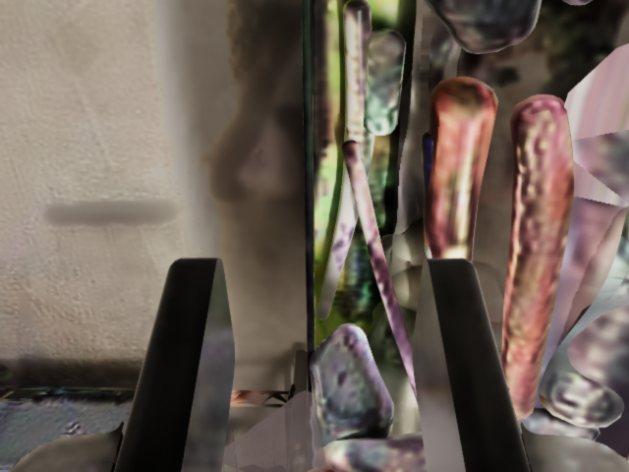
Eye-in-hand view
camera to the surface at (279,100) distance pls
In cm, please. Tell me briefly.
Roughly 100.0 centimetres from the viewpoint.
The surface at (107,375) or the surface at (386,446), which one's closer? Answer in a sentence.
I'd say the surface at (386,446).
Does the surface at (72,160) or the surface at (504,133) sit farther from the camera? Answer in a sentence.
That would be the surface at (72,160).
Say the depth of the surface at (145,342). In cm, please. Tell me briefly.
Estimated at 131.4 centimetres.
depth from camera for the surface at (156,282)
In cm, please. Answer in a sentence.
The depth is 122.0 centimetres.
